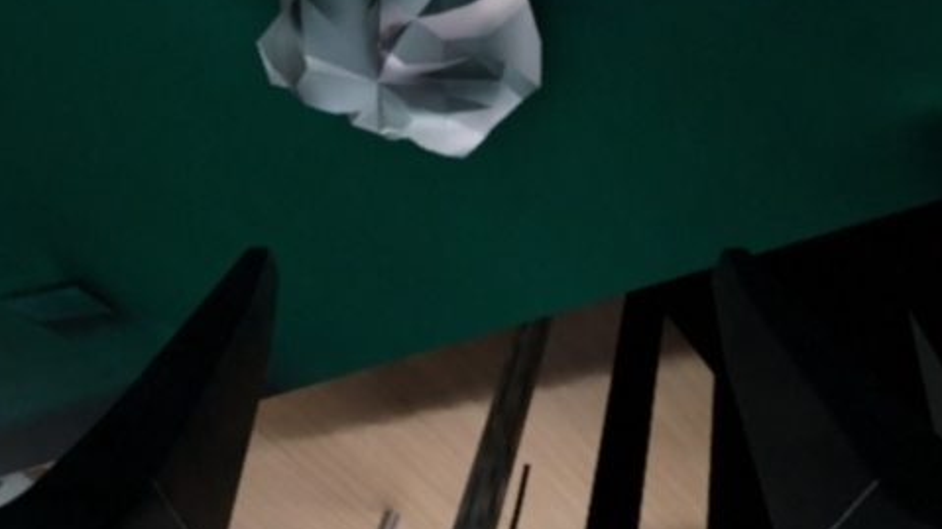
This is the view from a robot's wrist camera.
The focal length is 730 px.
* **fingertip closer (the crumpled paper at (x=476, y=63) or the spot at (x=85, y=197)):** the crumpled paper at (x=476, y=63)
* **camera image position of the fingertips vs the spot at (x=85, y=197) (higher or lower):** lower
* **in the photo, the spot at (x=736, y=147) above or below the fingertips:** above
